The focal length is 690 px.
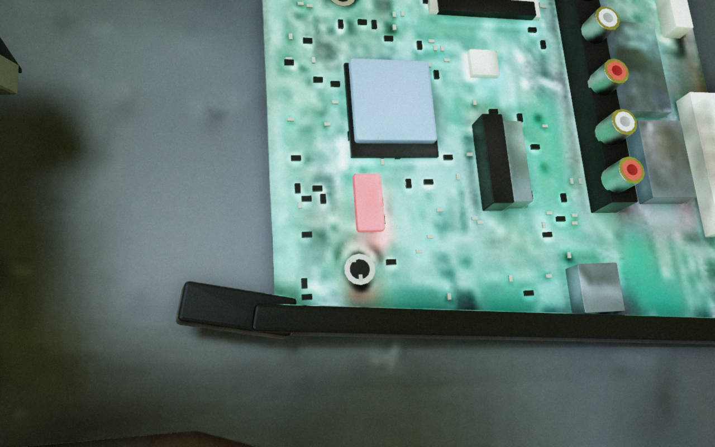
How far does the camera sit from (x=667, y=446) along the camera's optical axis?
208 millimetres

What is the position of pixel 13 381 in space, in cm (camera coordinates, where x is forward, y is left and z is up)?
(19.1, 9.5, -4.4)

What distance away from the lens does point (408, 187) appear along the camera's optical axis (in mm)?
195

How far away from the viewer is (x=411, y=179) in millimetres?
197

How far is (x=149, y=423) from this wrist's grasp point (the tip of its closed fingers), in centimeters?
6.1

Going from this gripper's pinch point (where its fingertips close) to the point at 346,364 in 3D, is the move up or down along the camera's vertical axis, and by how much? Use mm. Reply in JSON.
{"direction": "down", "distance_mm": 25}

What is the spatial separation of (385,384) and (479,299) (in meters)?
0.038

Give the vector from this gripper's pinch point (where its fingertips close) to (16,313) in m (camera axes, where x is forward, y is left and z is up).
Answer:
(0.040, 0.012, -0.009)

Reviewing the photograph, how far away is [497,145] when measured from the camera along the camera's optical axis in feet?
0.646

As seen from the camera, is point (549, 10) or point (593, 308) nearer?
point (593, 308)

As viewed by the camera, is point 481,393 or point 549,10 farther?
point 549,10

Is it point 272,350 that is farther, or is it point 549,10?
point 549,10

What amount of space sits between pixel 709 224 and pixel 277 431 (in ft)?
0.474

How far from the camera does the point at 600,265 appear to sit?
0.195 meters

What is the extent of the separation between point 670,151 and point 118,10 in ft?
0.579

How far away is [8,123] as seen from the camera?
204mm

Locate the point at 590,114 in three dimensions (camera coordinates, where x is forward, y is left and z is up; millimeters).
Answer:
(207, -70, 33)

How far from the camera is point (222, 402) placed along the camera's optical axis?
196 mm

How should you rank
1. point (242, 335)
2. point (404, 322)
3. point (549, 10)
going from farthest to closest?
point (549, 10) → point (242, 335) → point (404, 322)

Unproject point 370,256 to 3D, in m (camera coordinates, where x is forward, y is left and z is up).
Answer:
(0.188, -0.003, -0.009)

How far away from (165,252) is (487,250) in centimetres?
9.4

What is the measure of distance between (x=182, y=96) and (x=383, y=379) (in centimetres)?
10.5

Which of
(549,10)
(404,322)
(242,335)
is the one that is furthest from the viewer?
(549,10)

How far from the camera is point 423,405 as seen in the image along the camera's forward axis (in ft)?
0.664

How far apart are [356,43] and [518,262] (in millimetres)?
80

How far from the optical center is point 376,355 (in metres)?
0.204
